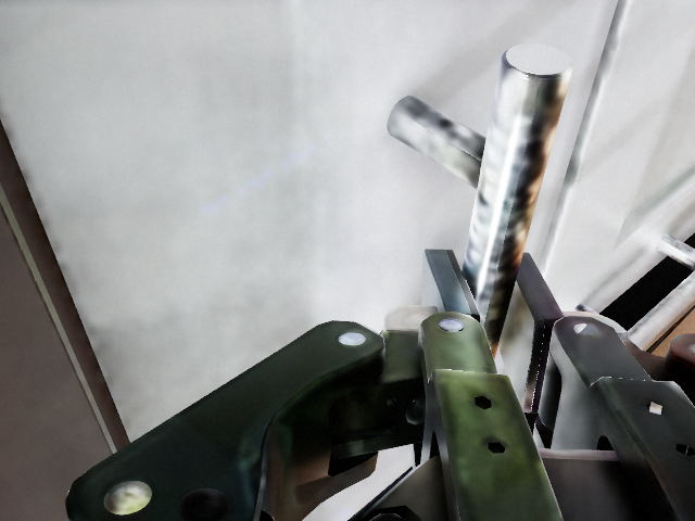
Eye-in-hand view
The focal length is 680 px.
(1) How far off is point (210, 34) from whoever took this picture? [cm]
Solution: Point (210, 34) lies at roughly 10.3 cm from the camera.
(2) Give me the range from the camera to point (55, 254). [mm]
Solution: From where the picture was taken, point (55, 254) is about 107 mm away.
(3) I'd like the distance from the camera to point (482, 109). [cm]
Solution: The distance from the camera to point (482, 109) is 16.8 cm.
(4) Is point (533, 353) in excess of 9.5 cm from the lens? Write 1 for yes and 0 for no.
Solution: 1
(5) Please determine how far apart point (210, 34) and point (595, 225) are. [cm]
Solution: Point (210, 34) and point (595, 225) are 20.8 cm apart.
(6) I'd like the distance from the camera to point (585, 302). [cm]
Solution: Point (585, 302) is at a depth of 32.4 cm.
